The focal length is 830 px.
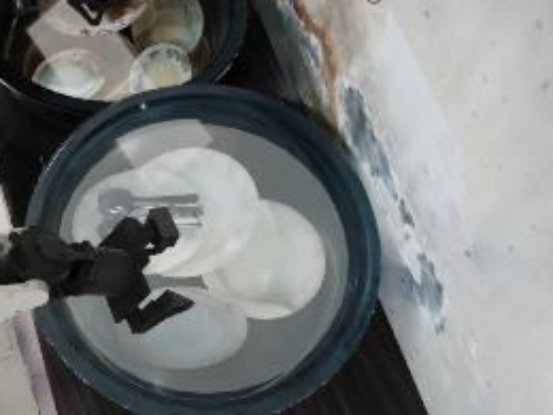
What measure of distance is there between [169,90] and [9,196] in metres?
0.349

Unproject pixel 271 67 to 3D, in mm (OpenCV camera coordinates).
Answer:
(-11, -294, 1734)

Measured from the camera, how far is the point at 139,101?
1433 mm

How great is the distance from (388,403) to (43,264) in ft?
2.544

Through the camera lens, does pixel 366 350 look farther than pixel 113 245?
Yes

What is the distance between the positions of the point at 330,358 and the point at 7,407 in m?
0.839

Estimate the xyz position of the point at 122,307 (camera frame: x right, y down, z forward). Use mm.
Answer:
(-184, 119, 1003)

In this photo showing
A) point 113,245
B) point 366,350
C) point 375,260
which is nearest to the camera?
point 113,245

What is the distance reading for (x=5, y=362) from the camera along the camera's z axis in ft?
6.005

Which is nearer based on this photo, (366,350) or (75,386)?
(75,386)

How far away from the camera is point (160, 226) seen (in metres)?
0.965

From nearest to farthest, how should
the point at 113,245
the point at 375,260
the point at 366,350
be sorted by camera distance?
1. the point at 113,245
2. the point at 375,260
3. the point at 366,350

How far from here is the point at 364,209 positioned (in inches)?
55.84

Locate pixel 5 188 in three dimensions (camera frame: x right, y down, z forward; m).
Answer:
(-0.486, -0.035, 1.513)

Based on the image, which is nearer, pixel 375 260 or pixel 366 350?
pixel 375 260

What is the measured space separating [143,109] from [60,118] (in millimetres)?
202

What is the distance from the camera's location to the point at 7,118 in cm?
157.5

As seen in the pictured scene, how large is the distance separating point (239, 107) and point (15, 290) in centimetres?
67.9

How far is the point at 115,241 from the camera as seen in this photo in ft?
3.366

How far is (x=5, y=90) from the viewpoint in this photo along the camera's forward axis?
62.99 inches

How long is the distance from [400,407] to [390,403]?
20 mm

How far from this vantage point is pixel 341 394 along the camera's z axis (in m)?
1.453

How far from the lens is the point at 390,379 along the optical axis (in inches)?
58.28
